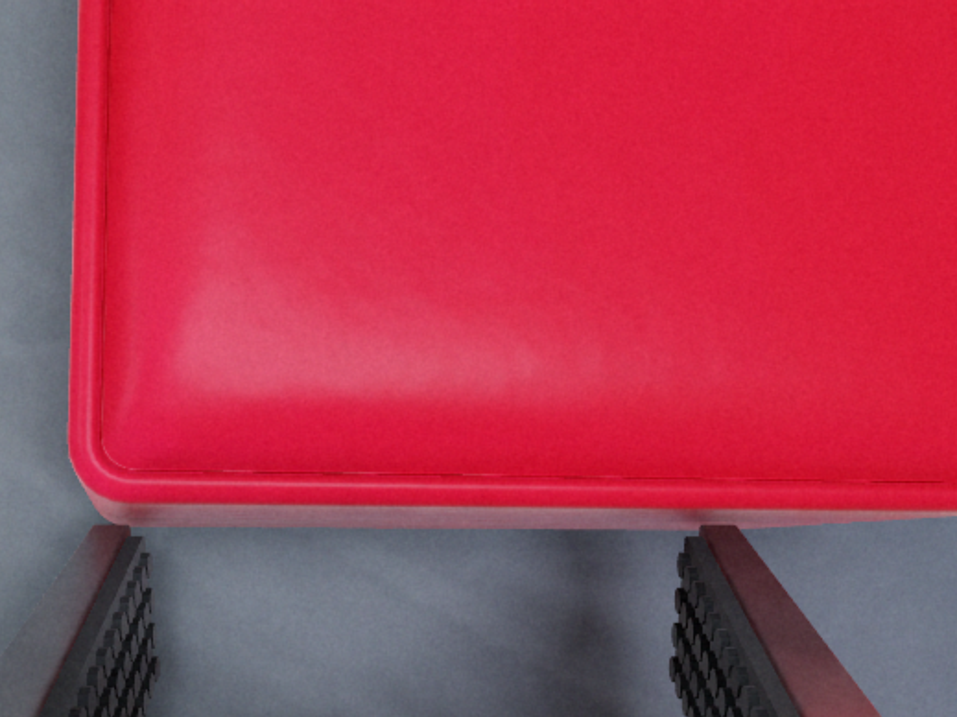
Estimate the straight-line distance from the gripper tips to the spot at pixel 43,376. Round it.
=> 6cm.
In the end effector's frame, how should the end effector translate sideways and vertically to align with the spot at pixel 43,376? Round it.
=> 5cm left; 2cm up.
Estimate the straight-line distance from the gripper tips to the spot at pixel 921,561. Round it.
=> 10cm.
